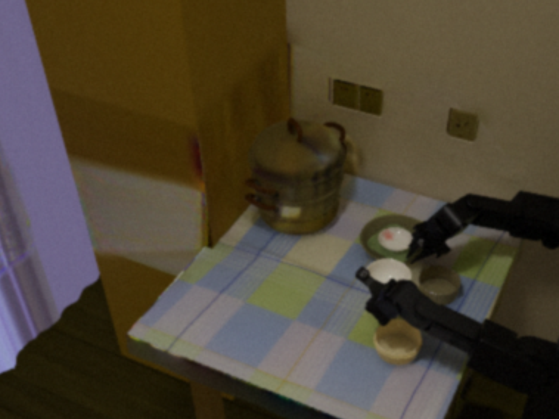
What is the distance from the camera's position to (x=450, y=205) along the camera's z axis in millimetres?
1914

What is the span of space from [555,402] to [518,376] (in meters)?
0.855

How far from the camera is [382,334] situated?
6.374ft

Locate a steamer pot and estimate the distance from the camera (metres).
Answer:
(322, 214), 2.208 metres

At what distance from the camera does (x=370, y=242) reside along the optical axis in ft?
7.264

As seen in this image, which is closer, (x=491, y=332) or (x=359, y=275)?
(x=491, y=332)

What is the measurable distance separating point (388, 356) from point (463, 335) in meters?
0.256

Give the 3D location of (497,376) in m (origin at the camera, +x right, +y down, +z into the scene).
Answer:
(0.473, 0.362, 1.636)

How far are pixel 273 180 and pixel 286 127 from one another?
0.183 m

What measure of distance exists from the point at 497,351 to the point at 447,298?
1.309 feet

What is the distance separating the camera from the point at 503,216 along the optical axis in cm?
193.3

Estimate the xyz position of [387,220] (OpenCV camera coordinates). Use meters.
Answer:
(0.320, 0.033, 2.268)

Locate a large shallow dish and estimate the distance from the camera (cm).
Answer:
(393, 219), 226.8 cm

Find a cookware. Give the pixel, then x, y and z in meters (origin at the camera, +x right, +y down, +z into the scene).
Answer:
(294, 161), at (0.041, -0.130, 2.093)

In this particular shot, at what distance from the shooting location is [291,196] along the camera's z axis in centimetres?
213.2

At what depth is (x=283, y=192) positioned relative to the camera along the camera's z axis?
6.976 ft

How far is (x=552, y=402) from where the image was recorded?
236.0cm

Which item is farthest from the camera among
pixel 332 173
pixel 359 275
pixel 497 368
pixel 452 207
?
pixel 332 173

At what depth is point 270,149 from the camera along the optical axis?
2131 millimetres

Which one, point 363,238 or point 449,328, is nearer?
point 449,328
